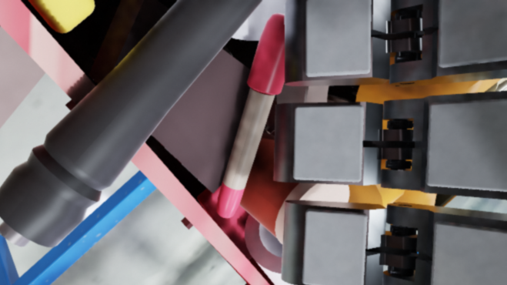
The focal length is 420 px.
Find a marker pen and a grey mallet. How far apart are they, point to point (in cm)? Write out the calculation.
Marker pen: at (248, 125), depth ≈ 18.4 cm
Grey mallet: at (104, 121), depth ≈ 12.0 cm
Offset across the image ≈ 4.7 cm
Depth offset = 18.4 - 12.0 = 6.4 cm
Total distance = √(offset across the image² + depth offset²) = √(4.7² + 6.4²) = 7.9 cm
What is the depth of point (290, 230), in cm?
15.0
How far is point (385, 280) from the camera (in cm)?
14.7
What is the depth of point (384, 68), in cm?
14.4
